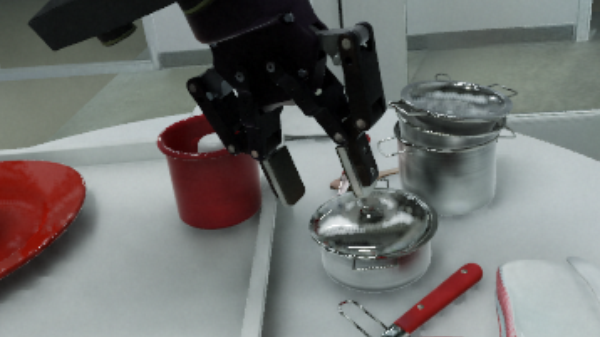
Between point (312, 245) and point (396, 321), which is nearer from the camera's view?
point (396, 321)

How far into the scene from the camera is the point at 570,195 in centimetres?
53.6

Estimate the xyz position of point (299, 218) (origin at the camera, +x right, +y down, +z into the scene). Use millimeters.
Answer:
(0, 46, 555)

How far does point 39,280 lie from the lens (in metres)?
0.506

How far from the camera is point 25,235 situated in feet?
1.856

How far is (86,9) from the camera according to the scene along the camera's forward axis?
0.951 feet

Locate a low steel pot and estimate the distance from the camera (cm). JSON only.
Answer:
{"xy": [408, 264], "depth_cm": 44.1}

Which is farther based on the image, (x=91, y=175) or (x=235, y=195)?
(x=91, y=175)

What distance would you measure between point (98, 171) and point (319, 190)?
25.0cm

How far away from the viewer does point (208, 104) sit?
0.401m

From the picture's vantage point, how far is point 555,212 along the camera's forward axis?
516mm

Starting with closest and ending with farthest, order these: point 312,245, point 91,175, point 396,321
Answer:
point 396,321 < point 312,245 < point 91,175

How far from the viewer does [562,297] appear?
15.04 inches

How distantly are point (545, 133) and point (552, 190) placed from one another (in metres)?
1.184

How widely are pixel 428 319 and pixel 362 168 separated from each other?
0.408 feet

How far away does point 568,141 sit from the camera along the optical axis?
1.640 metres

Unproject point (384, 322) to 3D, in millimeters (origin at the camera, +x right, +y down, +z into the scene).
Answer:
(60, 108, 423)

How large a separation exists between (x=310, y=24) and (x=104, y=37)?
111 millimetres
